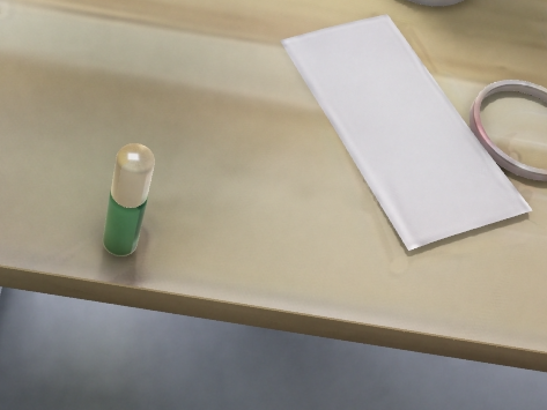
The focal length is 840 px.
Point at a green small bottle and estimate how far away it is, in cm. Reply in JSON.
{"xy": [115, 239], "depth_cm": 45.5}
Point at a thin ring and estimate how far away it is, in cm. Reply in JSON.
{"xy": [479, 135], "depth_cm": 55.6}
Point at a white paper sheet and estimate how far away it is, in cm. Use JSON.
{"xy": [345, 62], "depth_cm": 57.9}
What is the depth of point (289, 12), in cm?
59.9
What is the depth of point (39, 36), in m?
0.549
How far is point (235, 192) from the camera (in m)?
0.507
